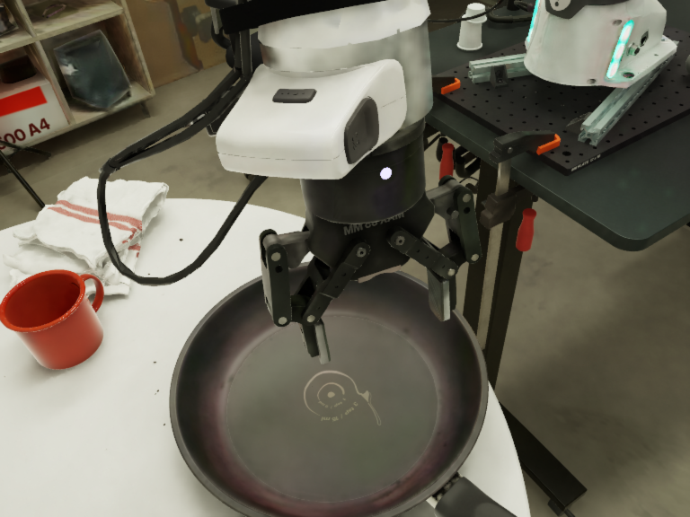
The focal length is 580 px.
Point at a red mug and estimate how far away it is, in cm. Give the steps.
Location: (51, 306)
Opposite edges: (52, 270), (52, 369)
Apparent size = 369 - 270 = 99 px
True size ≈ 11.3 cm
Distance = focal length · true size / apparent size = 580 · 11.3 / 99 = 66.2 cm
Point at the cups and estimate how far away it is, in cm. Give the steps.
Location: (468, 38)
Opposite edges: (469, 23), (469, 50)
Apparent size = 50 - 23 = 27 px
True size ≈ 4.4 cm
Distance = focal length · true size / apparent size = 580 · 4.4 / 27 = 94.5 cm
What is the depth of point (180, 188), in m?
2.139
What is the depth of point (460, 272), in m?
1.751
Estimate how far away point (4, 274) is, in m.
0.791
